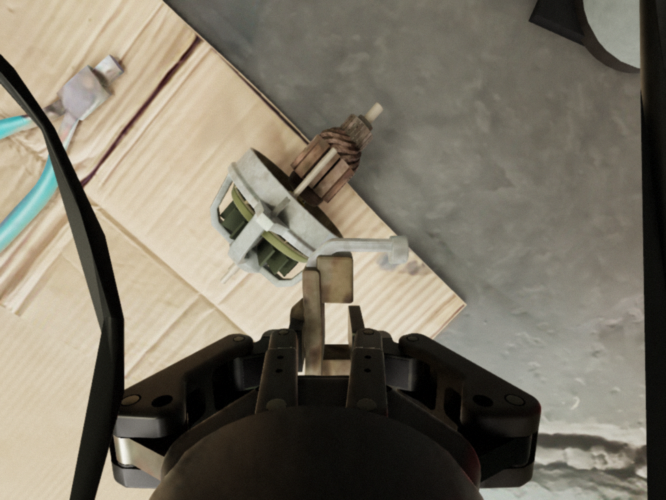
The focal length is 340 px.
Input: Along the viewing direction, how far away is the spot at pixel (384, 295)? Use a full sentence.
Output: The scene depth at the spot at pixel (384, 295) is 341 mm.
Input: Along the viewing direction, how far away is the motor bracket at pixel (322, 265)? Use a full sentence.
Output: The scene depth at the motor bracket at pixel (322, 265) is 167 mm.
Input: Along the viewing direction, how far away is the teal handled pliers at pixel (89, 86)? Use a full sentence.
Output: The scene depth at the teal handled pliers at pixel (89, 86) is 292 mm.
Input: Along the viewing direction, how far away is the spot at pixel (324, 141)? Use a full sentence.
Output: The scene depth at the spot at pixel (324, 141) is 241 mm.
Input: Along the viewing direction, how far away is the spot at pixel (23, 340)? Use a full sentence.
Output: The scene depth at the spot at pixel (23, 340) is 351 mm.
